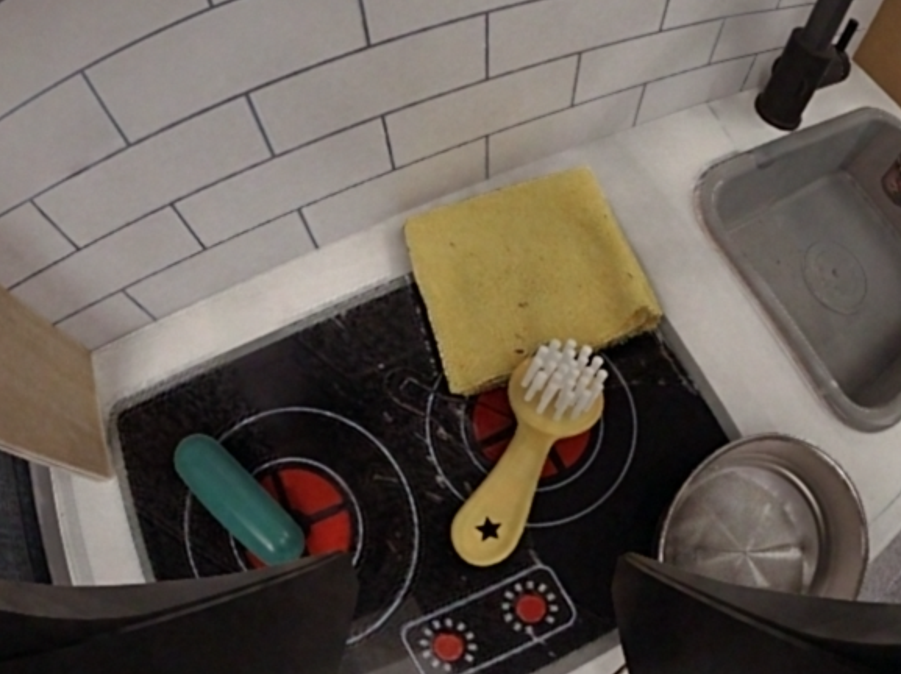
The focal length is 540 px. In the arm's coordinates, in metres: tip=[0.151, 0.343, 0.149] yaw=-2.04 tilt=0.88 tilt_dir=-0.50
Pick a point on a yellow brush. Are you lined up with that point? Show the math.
Yellow brush: at (573, 407)
Where the gripper would land if lowered vertically: (485, 562)
Gap right in the image ≈ 0.036 m
Gap up in the image ≈ 0.061 m
Image right, in the arm's axes = (cos(yaw), sin(yaw)) = (cos(-2.04), sin(-2.04)) = (-0.452, -0.892)
Image up, in the arm's axes = (-sin(yaw), cos(yaw)) = (0.892, -0.452)
Move = gap right · image right + gap up · image up = 0.036 · (-0.452, -0.892) + 0.061 · (0.892, -0.452) = (0.038, -0.060) m
New position = tip + move = (0.151, 0.343) + (0.038, -0.060) = (0.189, 0.283) m
Length of the move = √(0.038² + (-0.060)²) = 0.071 m
Lined up (within 0.02 m)? 0.071 ≥ 0.02, so no
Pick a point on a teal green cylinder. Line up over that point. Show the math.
Teal green cylinder: at (214, 467)
Where the gripper would land if lowered vertically: (485, 562)
Gap right in the image ≈ -0.110 m
Gap up in the image ≈ 0.029 m
Image right, in the arm's axes = (cos(yaw), sin(yaw)) = (cos(-2.04), sin(-2.04)) = (-0.452, -0.892)
Image up, in the arm's axes = (-sin(yaw), cos(yaw)) = (0.892, -0.452)
Move = gap right · image right + gap up · image up = -0.110 · (-0.452, -0.892) + 0.029 · (0.892, -0.452) = (0.076, 0.085) m
New position = tip + move = (0.151, 0.343) + (0.076, 0.085) = (0.227, 0.428) m
Length of the move = √(0.076² + 0.085²) = 0.114 m
Lined up to begin with (within 0.02 m)? 0.114 ≥ 0.02, so no
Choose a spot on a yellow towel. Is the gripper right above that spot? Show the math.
Yellow towel: at (480, 306)
Where the gripper would land if lowered vertically: (485, 562)
Gap right in the image ≈ -0.002 m
Gap up in the image ≈ 0.113 m
Image right, in the arm's axes = (cos(yaw), sin(yaw)) = (cos(-2.04), sin(-2.04)) = (-0.452, -0.892)
Image up, in the arm's axes = (-sin(yaw), cos(yaw)) = (0.892, -0.452)
Move = gap right · image right + gap up · image up = -0.002 · (-0.452, -0.892) + 0.113 · (0.892, -0.452) = (0.102, -0.049) m
New position = tip + move = (0.151, 0.343) + (0.102, -0.049) = (0.253, 0.294) m
Length of the move = √(0.102² + (-0.049)²) = 0.113 m
Lined up (within 0.02 m)? 0.113 ≥ 0.02, so no
